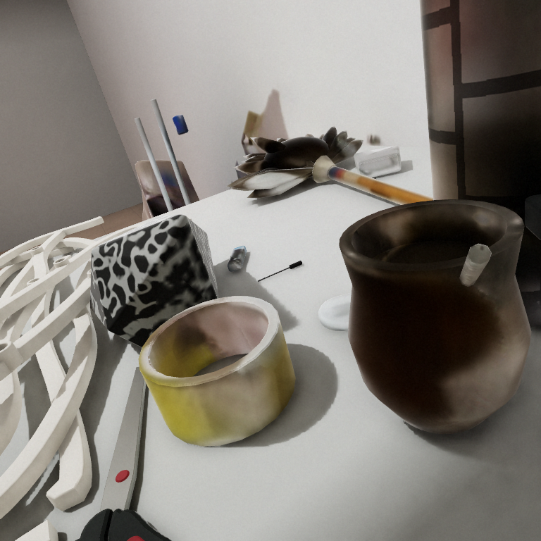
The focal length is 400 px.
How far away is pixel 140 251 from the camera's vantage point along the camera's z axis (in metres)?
0.29

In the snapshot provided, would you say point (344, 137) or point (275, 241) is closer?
point (275, 241)

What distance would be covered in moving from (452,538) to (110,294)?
0.27 meters

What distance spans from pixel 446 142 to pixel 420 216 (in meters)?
0.06

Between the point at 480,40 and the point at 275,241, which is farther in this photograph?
the point at 275,241

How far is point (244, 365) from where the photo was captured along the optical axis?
0.22 meters

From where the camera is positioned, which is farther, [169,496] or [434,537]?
[169,496]

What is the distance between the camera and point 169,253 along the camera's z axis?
28.7cm

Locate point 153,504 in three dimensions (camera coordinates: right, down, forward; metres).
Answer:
(-0.061, 0.122, 0.209)

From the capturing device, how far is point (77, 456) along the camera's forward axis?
237mm

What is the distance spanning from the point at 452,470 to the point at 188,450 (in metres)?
0.14

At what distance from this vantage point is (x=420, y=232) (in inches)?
8.51

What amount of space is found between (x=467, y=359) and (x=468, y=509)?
0.214 ft

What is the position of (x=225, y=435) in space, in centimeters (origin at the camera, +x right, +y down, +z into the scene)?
(-2.6, 9.5, 22.9)

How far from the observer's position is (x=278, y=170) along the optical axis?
0.65m

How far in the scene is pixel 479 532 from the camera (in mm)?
161

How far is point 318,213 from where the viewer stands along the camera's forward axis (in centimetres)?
55.8
